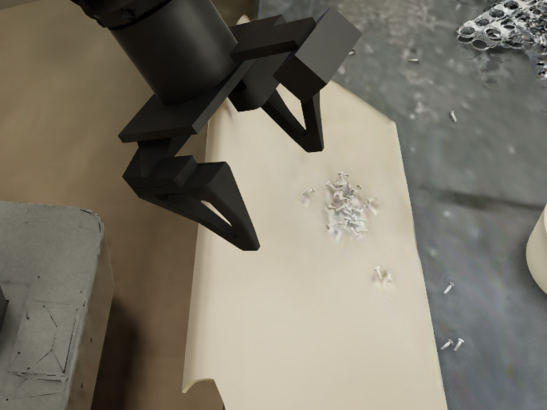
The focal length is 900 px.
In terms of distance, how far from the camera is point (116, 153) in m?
1.912

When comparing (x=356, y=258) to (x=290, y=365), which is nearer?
(x=290, y=365)

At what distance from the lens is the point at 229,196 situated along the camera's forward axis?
50.0cm

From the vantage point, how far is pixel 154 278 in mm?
1735

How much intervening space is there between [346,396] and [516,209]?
8.72 inches

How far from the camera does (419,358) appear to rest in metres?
0.638

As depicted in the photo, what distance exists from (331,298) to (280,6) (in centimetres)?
32.3

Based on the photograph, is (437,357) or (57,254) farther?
(57,254)

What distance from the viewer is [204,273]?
26.58 inches

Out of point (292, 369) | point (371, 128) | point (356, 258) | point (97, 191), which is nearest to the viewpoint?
point (292, 369)

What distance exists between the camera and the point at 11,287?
4.678 ft

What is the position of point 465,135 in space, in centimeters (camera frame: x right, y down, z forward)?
(16.4, -5.9, 76.9)

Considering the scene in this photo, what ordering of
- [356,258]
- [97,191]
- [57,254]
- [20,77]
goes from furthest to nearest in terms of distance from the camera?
1. [20,77]
2. [97,191]
3. [57,254]
4. [356,258]

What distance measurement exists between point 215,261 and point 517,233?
24.1cm

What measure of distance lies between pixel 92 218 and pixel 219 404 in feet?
1.314

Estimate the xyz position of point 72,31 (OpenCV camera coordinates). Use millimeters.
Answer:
(-475, -412, 2121)

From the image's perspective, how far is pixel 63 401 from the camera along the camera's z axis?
131.7cm

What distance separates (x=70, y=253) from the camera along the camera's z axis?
146.5 cm

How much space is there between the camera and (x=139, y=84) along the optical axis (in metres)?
2.032

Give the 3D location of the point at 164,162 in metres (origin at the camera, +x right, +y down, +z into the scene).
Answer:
(-0.063, -0.024, 0.515)

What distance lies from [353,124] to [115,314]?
40.42 inches

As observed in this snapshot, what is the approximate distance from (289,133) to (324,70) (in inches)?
6.02

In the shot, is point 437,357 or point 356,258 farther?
point 356,258
